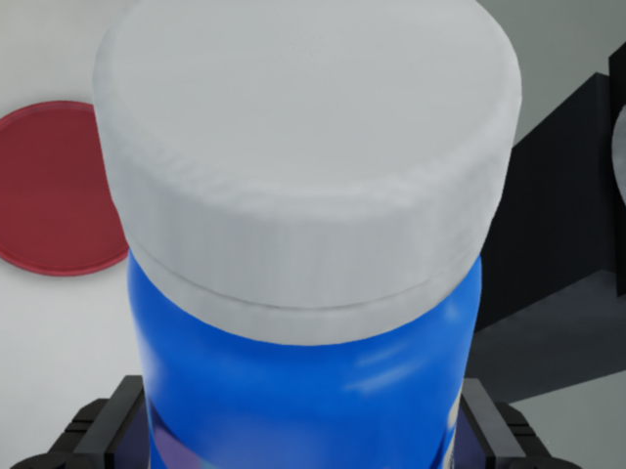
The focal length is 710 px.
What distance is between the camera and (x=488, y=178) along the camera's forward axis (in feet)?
0.200

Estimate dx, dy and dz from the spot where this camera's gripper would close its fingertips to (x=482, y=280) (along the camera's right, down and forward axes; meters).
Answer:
(0.135, -0.004, 0.405)

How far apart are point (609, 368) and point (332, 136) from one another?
0.590 meters

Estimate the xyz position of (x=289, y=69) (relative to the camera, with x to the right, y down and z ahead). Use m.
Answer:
(-0.002, -0.015, 0.063)

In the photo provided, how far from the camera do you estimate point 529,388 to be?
67.7cm

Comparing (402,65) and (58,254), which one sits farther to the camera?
(58,254)

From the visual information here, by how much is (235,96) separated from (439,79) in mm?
18

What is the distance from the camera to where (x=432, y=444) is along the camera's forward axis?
0.312 ft

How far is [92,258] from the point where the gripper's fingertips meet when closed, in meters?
0.204

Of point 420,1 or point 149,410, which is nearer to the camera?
point 420,1

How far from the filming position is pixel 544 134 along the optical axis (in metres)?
0.513

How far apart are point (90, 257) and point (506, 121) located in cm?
29.1

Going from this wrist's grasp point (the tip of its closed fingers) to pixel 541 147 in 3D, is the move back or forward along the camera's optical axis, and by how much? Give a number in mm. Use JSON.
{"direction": "forward", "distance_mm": 363}

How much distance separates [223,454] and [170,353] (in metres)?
0.016

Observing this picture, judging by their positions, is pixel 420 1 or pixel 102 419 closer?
pixel 420 1

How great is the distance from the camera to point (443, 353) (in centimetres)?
7.9

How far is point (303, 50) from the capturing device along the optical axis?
2.56 inches

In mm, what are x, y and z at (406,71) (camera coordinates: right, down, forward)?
(8, -14, 63)

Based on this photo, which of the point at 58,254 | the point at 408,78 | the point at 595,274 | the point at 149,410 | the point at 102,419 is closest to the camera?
the point at 408,78

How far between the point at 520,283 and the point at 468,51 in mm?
452

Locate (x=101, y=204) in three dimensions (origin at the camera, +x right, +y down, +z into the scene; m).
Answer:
(-0.100, -0.014, 0.337)

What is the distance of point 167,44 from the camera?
0.065 m

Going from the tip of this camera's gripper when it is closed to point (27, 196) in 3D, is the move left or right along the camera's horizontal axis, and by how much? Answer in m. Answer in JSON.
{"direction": "left", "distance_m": 0.129}

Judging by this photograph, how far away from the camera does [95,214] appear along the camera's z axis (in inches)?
13.15

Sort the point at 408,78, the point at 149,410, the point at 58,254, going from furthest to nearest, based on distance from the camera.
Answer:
the point at 58,254 > the point at 149,410 > the point at 408,78

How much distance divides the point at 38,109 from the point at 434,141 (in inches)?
12.80

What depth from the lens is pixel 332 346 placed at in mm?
71
